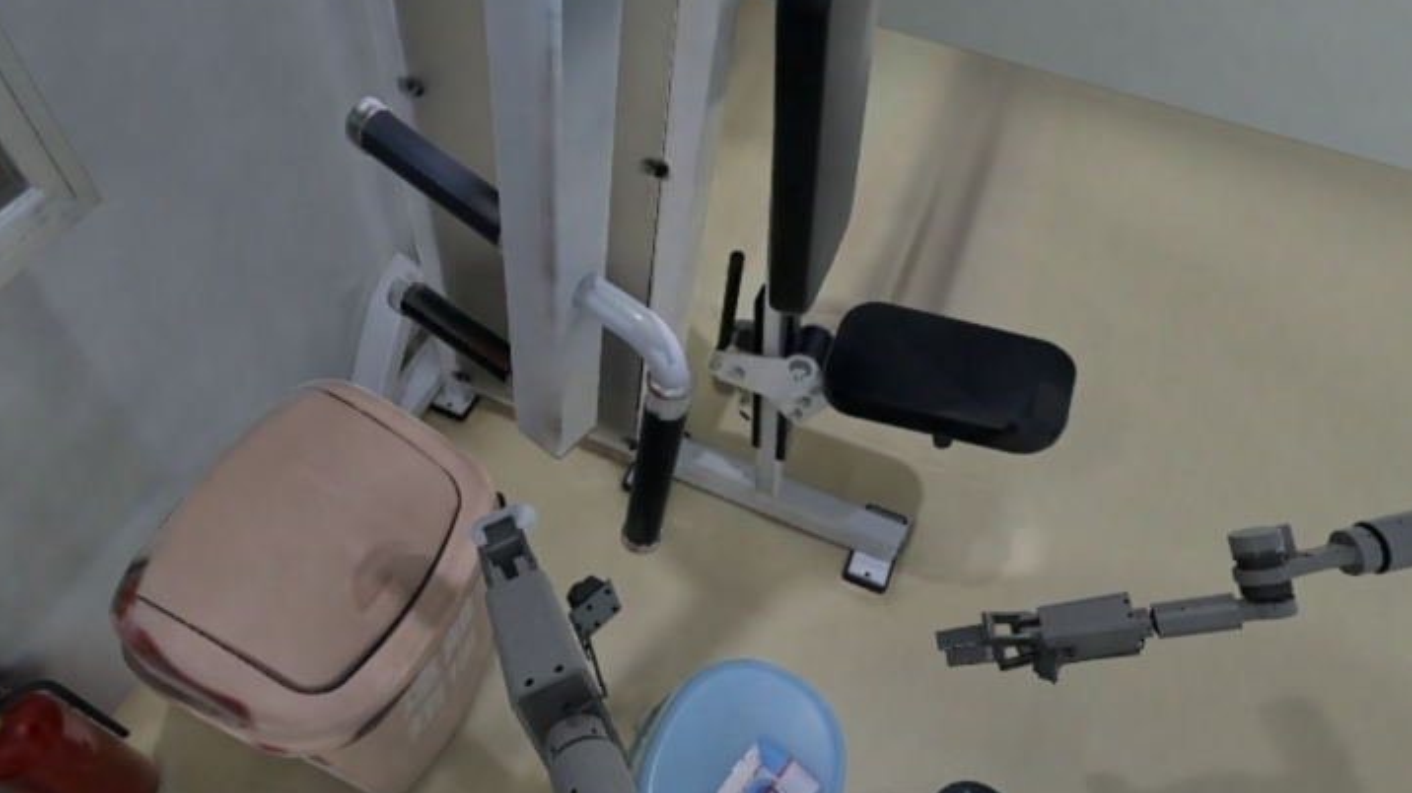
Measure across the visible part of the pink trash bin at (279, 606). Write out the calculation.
Real size ≈ 47.5 cm
Opposite edges: (241, 739), (416, 418)
Size in the image = √((416 − 241)² + (739 − 418)²) = 366 px
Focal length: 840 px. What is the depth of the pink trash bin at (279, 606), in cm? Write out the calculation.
Depth = focal length × real size ÷ size in the image = 840 × 47.5 ÷ 366 = 109.0 cm
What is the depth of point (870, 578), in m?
1.771
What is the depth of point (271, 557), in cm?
104.1
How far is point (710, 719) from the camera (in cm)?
117.3
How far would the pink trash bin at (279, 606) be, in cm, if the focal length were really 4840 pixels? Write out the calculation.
Depth = focal length × real size ÷ size in the image = 4840 × 47.5 ÷ 366 = 628.1 cm
